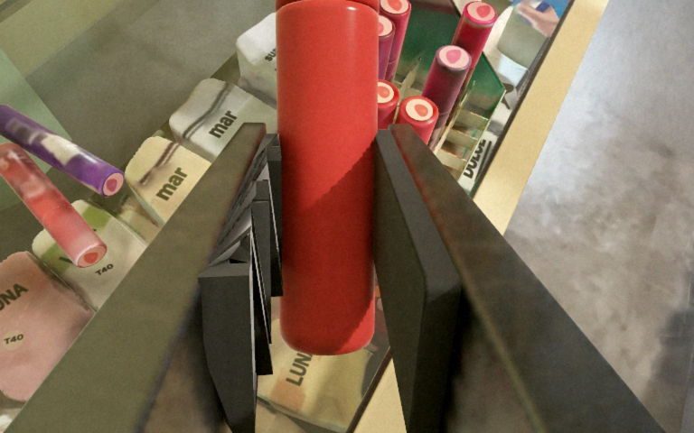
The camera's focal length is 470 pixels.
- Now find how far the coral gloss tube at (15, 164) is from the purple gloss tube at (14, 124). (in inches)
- about 1 inch
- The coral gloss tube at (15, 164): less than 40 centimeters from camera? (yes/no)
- yes
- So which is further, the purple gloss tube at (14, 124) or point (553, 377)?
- the purple gloss tube at (14, 124)
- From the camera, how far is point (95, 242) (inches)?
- about 9 inches
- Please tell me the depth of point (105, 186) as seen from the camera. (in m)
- about 0.25 meters
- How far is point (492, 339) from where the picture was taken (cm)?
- about 3 centimeters
